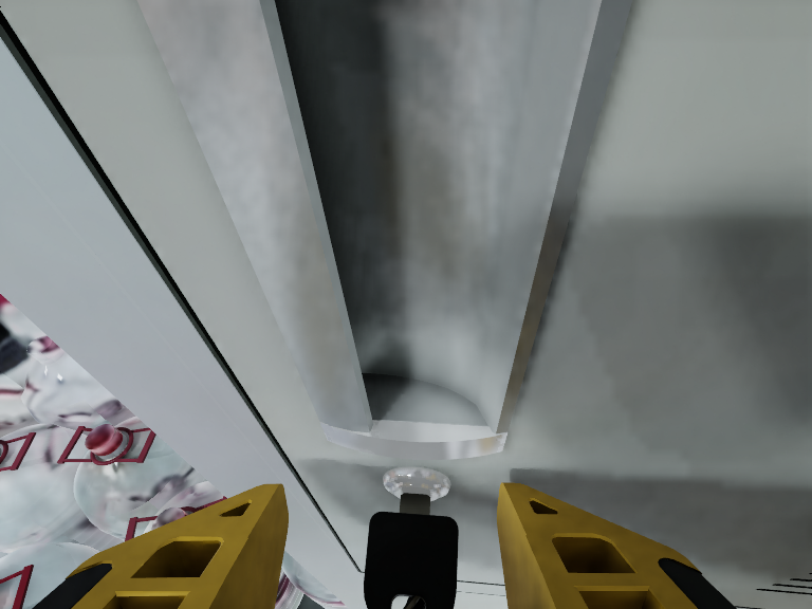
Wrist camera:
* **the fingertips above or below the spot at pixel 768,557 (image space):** Above
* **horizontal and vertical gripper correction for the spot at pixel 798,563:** Right 13.9 cm, down 5.8 cm
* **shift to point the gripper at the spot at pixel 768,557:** Right 12.7 cm, down 5.5 cm
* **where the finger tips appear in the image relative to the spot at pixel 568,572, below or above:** Above
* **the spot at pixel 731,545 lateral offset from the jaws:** Right 10.9 cm
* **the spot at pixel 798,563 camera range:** 14.0 cm
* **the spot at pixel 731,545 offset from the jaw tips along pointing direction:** 1.7 cm
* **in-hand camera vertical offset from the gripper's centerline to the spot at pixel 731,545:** Down 4.5 cm
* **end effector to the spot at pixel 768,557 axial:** 1.9 cm
